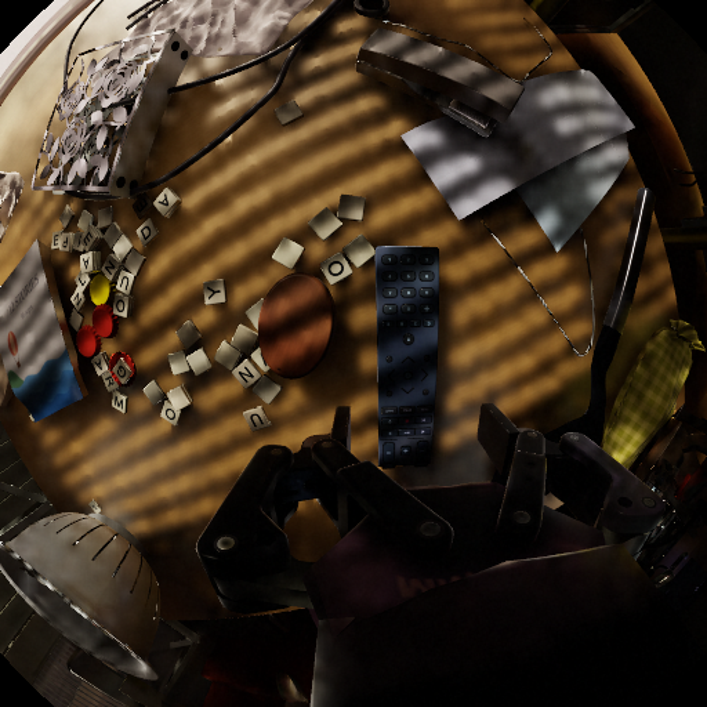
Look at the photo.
**Question:** What's the horizontal offset of the blank letter tile at column 345, row 209 from the tool tip in this view? Reply in plain English.
**Answer:** 4.1 cm to the left to line up with the blank letter tile at column 345, row 209.

**Question:** What's the horizontal offset of the book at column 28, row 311 from the tool tip in this view? Reply in plain English.
**Answer:** 37.9 cm to the left to line up with the book.

**Question:** What's the horizontal offset of the white paper sheets at column 551, row 111 from the tool tip in this view? Reply in plain English.
**Answer:** 13.5 cm to the right to line up with the white paper sheets at column 551, row 111.

